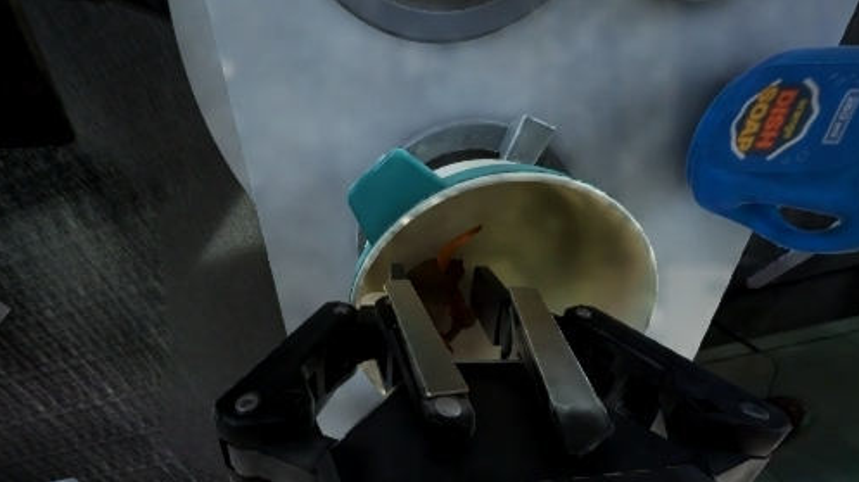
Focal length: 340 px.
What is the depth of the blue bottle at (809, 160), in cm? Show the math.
Actual size ≈ 8.4 cm
Edge pixels: (809, 47), (809, 253)
Size in pixels = 253 - 47 = 206 px
Distance = focal length · actual size / size in pixels = 340 · 8.4 / 206 = 13.9 cm
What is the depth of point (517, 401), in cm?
8.5
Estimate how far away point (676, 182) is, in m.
0.196
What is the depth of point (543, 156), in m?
0.180
